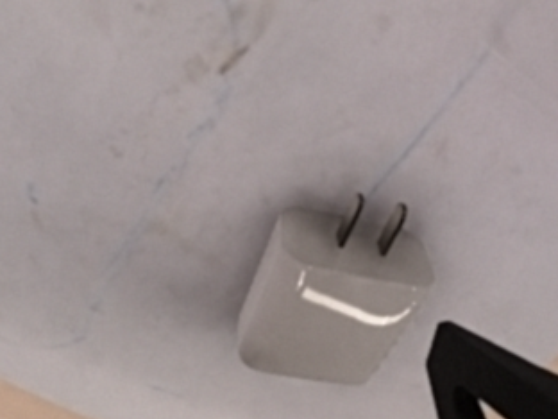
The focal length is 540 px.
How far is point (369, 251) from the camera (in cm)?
14.9
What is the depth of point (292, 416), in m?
0.22
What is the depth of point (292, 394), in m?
0.21
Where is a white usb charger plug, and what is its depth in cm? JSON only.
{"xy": [290, 323], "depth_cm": 14.7}
